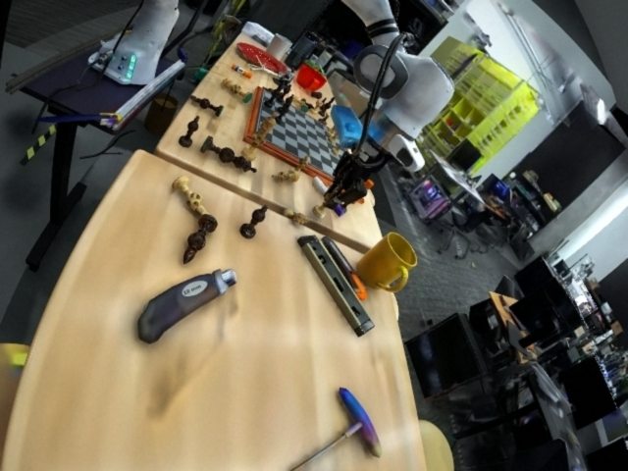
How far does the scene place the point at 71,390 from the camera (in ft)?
0.719

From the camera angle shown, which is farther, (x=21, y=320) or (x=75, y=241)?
(x=75, y=241)

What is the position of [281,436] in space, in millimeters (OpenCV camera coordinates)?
(-41, 248, 331)

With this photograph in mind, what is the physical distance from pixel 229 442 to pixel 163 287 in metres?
0.207

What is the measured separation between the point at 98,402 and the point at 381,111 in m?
0.580

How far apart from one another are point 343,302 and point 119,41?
34.35 inches

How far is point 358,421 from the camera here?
39.3cm

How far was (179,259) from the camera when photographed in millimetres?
407

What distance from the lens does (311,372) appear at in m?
0.423

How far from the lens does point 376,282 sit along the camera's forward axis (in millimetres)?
628

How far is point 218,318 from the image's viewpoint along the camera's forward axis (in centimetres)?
39.0

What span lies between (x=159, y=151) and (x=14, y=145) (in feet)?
5.167

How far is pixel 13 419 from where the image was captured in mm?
158

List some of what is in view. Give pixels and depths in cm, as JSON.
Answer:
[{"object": "yellow mug", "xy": [394, 248], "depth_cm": 66.7}, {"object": "red plate", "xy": [274, 64], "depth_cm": 128.0}]

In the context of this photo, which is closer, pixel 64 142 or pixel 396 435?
pixel 396 435

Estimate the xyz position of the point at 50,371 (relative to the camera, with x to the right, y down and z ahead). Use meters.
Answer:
(-0.265, 0.137, 0.214)

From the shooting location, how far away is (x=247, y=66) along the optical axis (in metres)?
1.082

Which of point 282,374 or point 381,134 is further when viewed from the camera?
point 381,134
